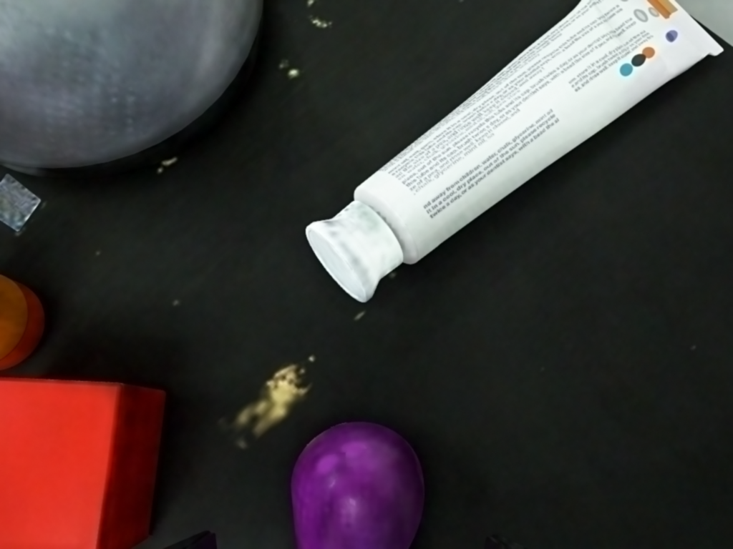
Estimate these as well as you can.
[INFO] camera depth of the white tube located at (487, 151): 21.4 centimetres
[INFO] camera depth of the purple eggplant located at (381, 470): 18.3 centimetres
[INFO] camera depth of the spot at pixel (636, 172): 24.6 centimetres
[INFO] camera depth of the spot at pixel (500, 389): 22.5 centimetres
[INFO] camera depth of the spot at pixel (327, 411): 22.2 centimetres
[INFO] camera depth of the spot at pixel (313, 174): 24.2 centimetres
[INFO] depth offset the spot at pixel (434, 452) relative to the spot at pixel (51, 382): 4.3 centimetres
